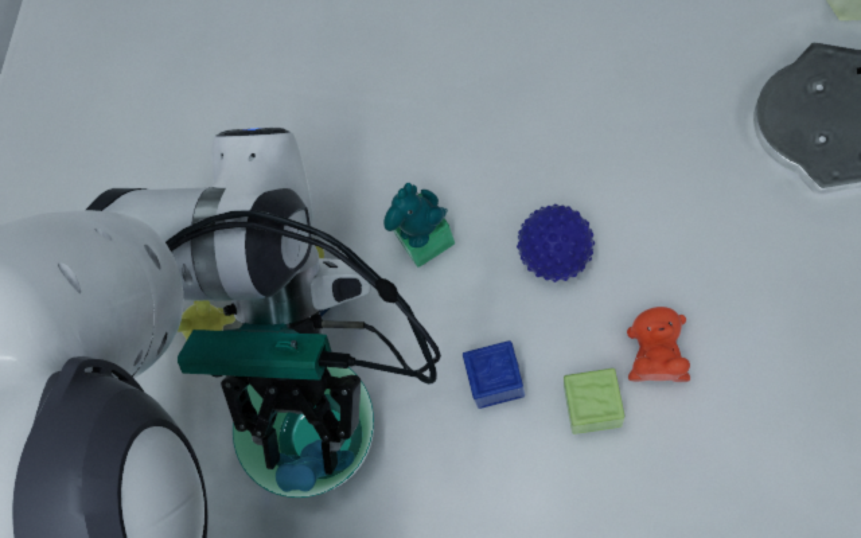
How much jaw opening does the purple spiky ball require? Round it.

The purple spiky ball is approximately 3 in in width.

How much jaw opening does the blue block located at x=491, y=370 require? Round it.

The blue block located at x=491, y=370 is approximately 2 in in width.

Depth to the dark teal animal toy located at x=415, y=219, please. Round it.

The distance between the lens and the dark teal animal toy located at x=415, y=219 is 41 in.

The light green block located at x=600, y=409 less wide than 2 in?

no

